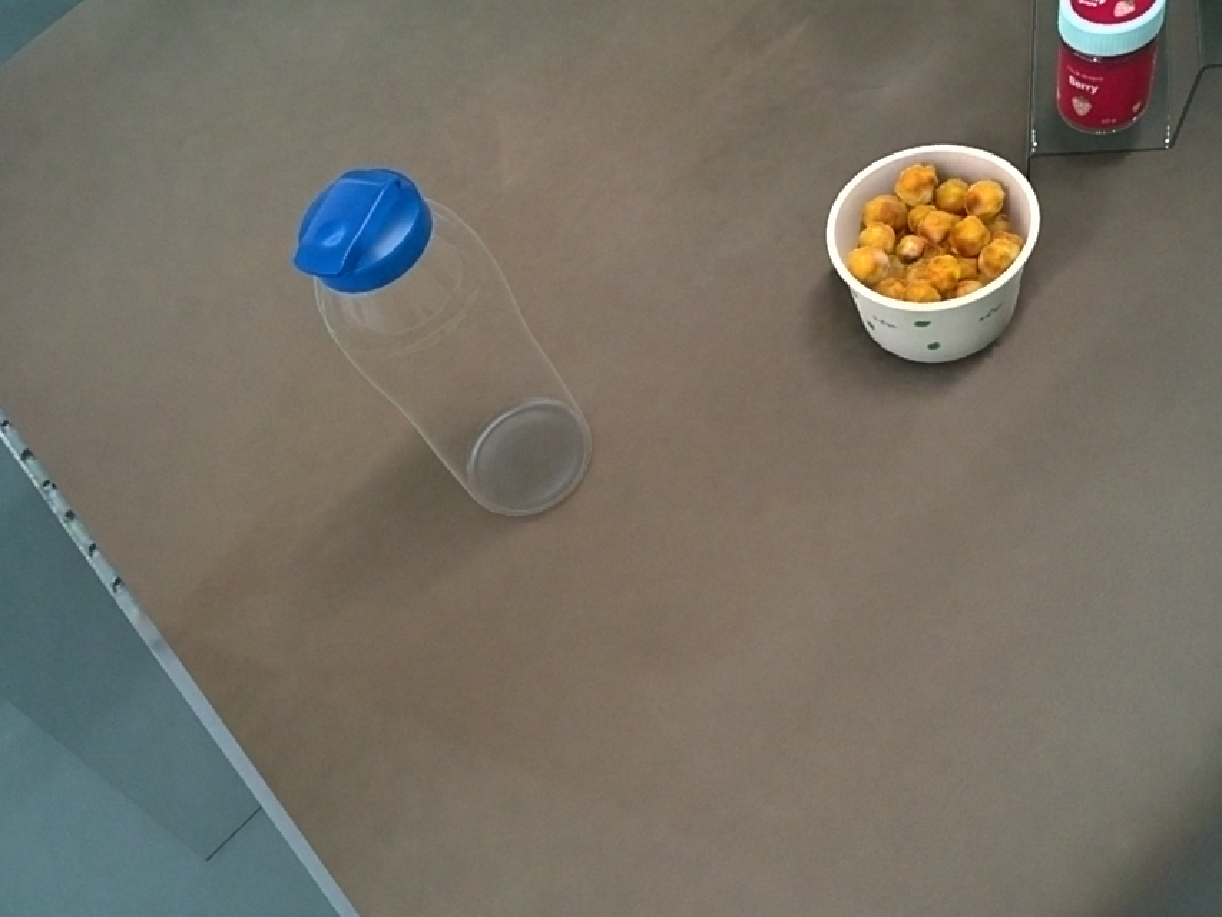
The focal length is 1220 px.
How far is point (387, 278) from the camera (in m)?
0.561
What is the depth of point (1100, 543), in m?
0.646
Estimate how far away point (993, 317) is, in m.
0.692
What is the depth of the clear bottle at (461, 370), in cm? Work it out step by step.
Real size: about 8.1 cm
Edges: (402, 412), (527, 325)
Size in pixels = sqrt((527 - 402)^2 + (412 - 325)^2) = 152 px
Depth = focal length * real size / size in pixels = 1220 * 8.1 / 152 = 65.0 cm
